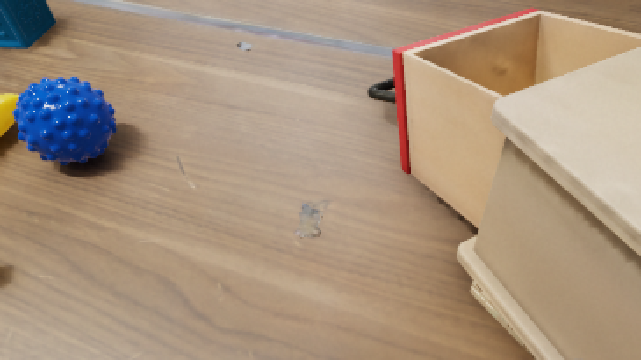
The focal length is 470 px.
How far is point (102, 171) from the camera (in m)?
0.343
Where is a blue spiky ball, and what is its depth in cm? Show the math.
Pixel: (64, 113)
Opposite edges: (64, 79), (64, 165)
Size in pixels = 165 - 79 = 86 px
True size ~ 6.0 cm
Depth = focal length * true size / size in pixels = 470 * 6.0 / 86 = 32.8 cm
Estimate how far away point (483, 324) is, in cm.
25.8
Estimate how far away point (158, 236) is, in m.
0.302
